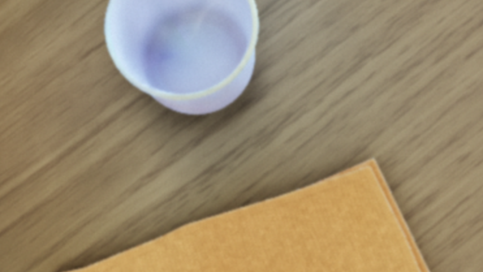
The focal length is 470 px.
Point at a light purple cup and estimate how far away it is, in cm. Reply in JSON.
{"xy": [152, 22], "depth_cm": 19.6}
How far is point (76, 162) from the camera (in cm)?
20.1
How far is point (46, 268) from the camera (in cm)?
19.7
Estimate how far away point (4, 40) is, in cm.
20.7
